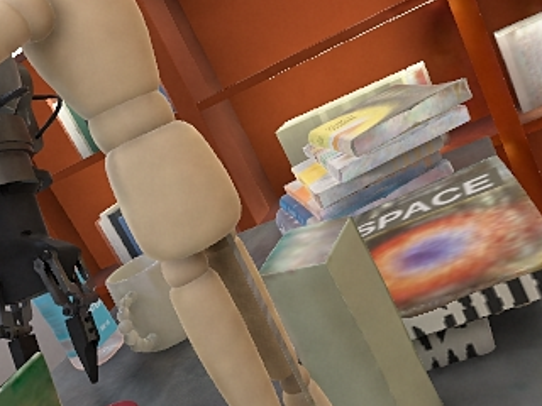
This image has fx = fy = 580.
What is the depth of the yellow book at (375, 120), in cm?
68.1
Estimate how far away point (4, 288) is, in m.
0.513
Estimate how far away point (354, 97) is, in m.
1.748
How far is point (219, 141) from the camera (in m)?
1.833
